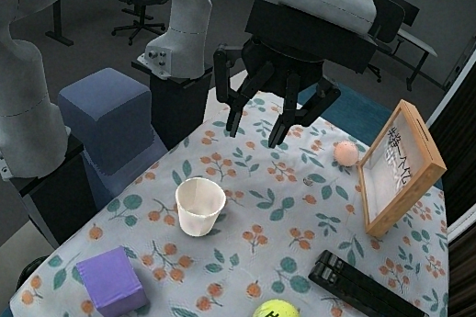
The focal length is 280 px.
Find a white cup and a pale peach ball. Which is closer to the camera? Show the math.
White cup: pixel (193, 197), depth ~ 45.8 cm
Pale peach ball: pixel (348, 154), depth ~ 64.6 cm
Compare the depths: 45.8 < 64.6
Closer: white cup
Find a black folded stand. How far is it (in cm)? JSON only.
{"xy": [355, 286], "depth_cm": 42.6}
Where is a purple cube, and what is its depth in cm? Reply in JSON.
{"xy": [121, 297], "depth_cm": 28.7}
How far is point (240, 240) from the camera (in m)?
0.469
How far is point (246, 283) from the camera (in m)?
0.416
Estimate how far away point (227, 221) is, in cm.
48.8
